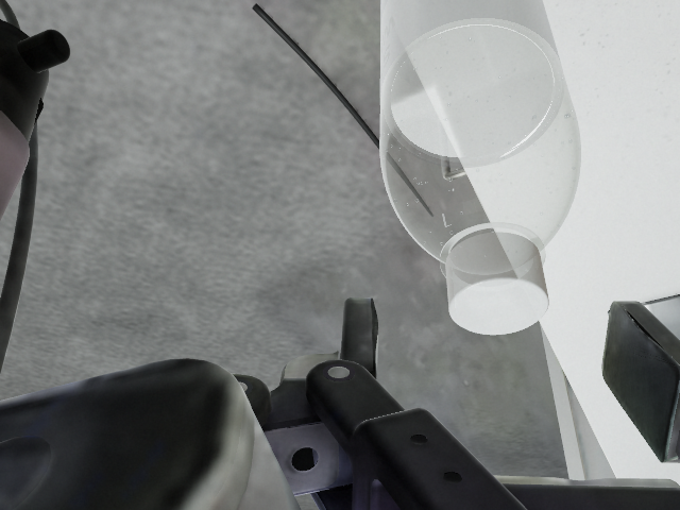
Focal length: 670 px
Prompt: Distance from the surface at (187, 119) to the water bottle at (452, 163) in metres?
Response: Around 1.49 m.

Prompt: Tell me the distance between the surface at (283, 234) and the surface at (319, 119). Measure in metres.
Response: Around 0.43 m.

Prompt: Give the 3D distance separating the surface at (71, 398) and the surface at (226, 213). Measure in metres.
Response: Around 1.81 m.

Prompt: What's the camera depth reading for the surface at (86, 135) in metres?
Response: Around 1.67 m.

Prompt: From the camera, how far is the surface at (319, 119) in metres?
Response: Around 1.60 m.

